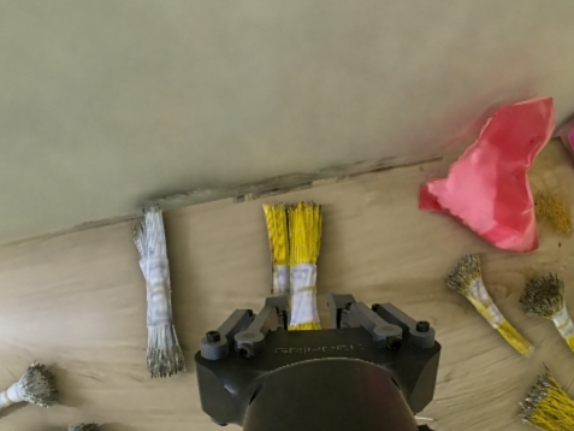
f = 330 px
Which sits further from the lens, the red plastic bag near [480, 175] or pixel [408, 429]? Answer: the red plastic bag near [480, 175]
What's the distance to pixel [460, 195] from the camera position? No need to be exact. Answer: 28 cm
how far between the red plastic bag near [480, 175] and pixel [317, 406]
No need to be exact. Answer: 27 cm
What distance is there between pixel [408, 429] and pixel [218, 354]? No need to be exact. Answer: 7 cm
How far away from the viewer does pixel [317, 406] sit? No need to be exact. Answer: 6 cm
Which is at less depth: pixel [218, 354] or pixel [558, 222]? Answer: pixel [218, 354]
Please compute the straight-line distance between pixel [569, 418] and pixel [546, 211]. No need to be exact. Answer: 24 cm
